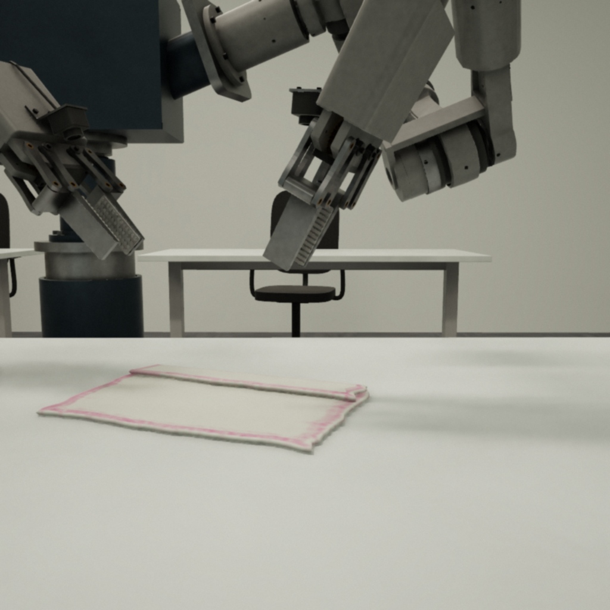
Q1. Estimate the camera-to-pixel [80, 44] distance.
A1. 34.0 inches.

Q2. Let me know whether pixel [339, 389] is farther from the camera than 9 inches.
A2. Yes.

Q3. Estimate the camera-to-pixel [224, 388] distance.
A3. 21.4 inches.

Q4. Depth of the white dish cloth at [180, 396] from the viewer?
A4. 20.5 inches.

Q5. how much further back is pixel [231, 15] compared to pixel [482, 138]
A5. 10.0 inches.

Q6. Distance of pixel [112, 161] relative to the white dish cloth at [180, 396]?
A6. 22.1 inches.

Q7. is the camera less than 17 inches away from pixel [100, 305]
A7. No.

